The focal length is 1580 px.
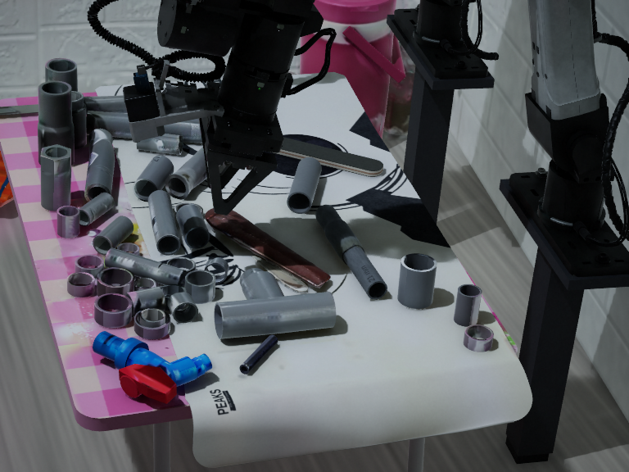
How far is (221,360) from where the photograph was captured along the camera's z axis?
1.427m

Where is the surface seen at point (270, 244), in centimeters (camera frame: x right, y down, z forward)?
(-4.4, 0.9, 158.1)

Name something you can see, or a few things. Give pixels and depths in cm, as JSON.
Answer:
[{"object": "upright pipe fitting", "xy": [61, 178], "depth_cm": 161.4}, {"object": "short wide gray coupling", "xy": [412, 271], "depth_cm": 150.3}, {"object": "short gray pipe", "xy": [299, 190], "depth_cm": 165.6}, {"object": "blue plastic tap", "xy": [138, 361], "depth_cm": 137.5}]

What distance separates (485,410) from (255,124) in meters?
0.338

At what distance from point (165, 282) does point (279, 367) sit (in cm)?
16.2

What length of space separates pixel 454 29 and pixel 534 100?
0.433 m

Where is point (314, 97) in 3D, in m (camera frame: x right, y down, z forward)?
(0.001, -0.167, 1.912)

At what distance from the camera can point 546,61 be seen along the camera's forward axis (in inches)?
60.11

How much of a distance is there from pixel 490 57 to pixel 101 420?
847mm

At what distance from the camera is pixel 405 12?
210.5 cm

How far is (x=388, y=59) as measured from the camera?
2357 millimetres

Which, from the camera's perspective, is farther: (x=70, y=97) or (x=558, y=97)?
(x=70, y=97)

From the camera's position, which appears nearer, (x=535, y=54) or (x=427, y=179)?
(x=535, y=54)

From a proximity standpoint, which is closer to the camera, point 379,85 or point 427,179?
point 427,179

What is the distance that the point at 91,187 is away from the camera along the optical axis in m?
1.635

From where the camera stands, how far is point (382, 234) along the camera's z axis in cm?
164.3

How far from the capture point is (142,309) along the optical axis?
57.73 inches

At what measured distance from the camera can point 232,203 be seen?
150.5 centimetres
